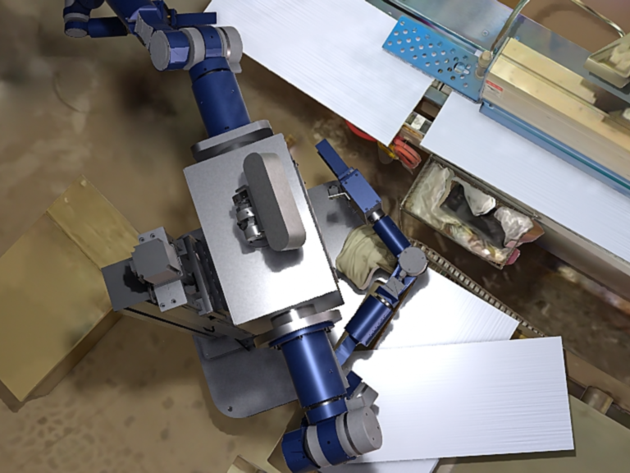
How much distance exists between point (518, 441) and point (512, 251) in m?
0.400

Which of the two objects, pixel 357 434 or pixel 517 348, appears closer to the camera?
pixel 357 434

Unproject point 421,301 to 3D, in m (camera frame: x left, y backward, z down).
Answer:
(-0.233, -2.129, 0.143)

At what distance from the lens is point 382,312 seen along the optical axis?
191.9cm

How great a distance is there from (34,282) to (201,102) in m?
1.224

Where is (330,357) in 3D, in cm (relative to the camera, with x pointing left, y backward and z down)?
(-2.5, -162.1, 20.2)

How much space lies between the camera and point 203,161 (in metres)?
1.625

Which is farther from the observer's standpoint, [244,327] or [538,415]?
[538,415]

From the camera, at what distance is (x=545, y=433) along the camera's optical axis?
2056mm

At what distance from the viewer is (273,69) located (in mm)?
2071

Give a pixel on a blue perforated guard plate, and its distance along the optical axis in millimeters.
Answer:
[410, 25], 2012 millimeters

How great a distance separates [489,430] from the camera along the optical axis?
206.5 centimetres

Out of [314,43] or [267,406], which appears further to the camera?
[267,406]

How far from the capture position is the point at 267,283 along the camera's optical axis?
1583mm

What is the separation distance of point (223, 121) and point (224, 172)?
11.3 centimetres

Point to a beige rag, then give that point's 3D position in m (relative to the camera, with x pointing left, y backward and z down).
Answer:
[358, 251], at (-0.102, -2.304, 0.036)

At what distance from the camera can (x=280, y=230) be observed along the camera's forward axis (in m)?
1.424

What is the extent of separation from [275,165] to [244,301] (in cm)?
25.5

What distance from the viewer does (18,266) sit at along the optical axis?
2723 millimetres
